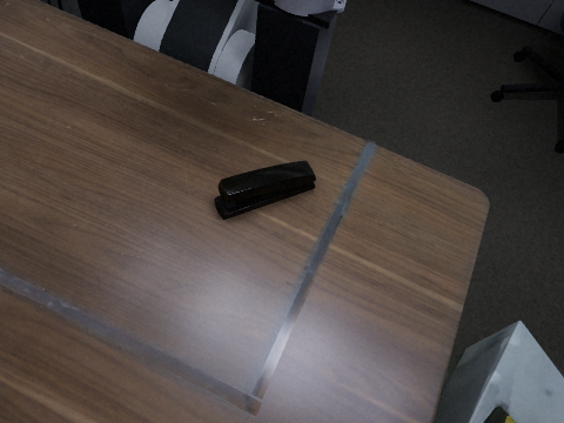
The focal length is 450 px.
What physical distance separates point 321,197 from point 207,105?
0.259 m

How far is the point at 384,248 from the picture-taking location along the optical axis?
0.667 meters

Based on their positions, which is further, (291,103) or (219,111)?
(291,103)

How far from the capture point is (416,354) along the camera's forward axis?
59.2 centimetres

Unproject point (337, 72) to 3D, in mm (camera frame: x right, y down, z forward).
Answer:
(265, -663, 2131)

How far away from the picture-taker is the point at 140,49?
2.688 feet

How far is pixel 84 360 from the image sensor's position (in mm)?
539

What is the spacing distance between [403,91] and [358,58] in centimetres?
28.2

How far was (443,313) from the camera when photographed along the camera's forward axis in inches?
24.64

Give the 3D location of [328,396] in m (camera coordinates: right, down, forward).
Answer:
(0.057, 0.228, 0.552)

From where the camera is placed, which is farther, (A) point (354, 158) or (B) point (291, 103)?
(B) point (291, 103)

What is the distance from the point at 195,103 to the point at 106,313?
0.379 meters

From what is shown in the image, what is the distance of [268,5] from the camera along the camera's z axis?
0.931 m

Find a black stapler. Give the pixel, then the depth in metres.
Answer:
(255, 190), 0.633 metres

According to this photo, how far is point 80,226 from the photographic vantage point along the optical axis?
0.628 metres

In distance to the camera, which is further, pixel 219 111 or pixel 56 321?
pixel 219 111

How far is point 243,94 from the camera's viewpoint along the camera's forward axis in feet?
2.601

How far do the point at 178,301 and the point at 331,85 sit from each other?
1.691 m
